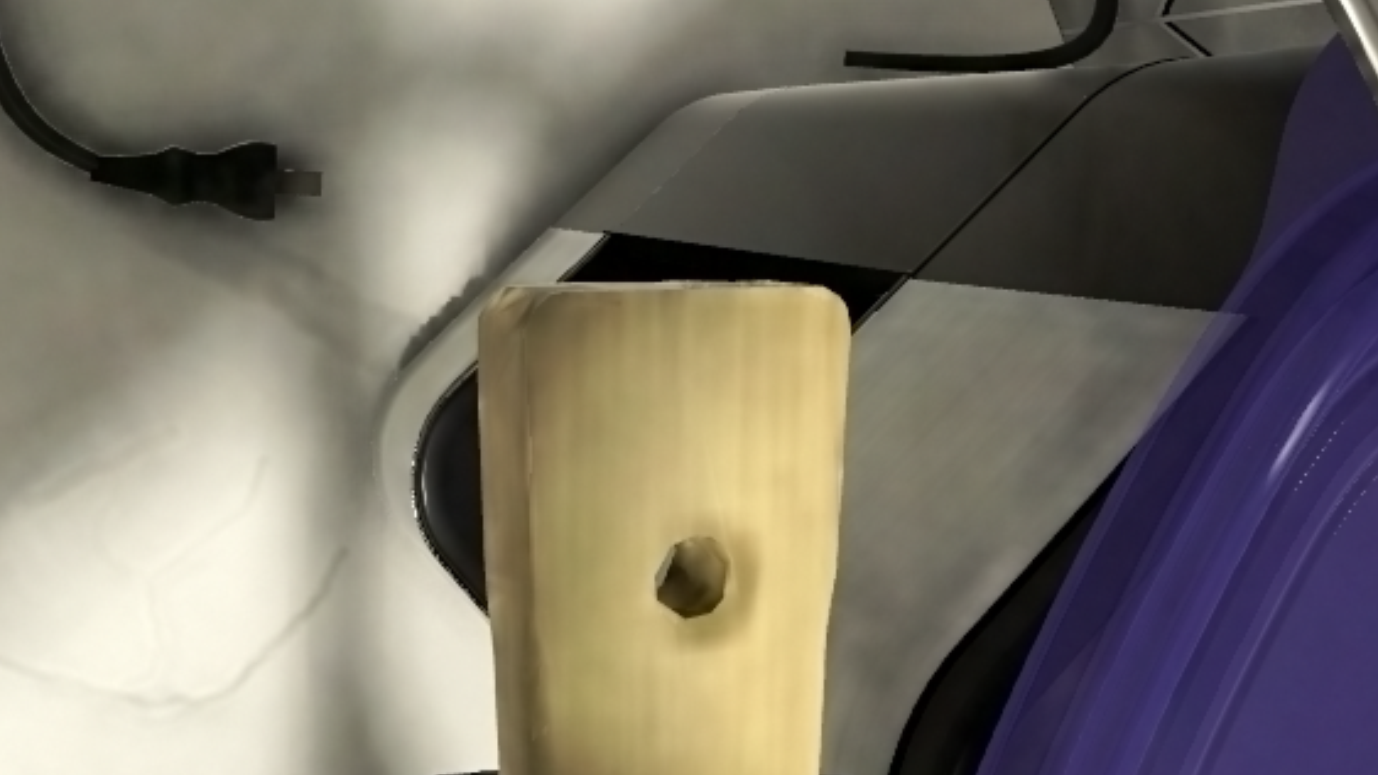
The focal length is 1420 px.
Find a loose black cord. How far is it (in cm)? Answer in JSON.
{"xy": [246, 165], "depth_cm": 34.6}
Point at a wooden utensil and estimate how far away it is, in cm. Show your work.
Location: (709, 665)
Edge pixels: (495, 680), (823, 680)
Size in pixels = 823 - 495 = 328 px
True size ≈ 2.3 cm
Depth = focal length * true size / size in pixels = 1420 * 2.3 / 328 = 10.0 cm
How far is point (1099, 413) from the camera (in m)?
0.176
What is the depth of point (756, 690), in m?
0.096
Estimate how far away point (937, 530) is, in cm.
17.9
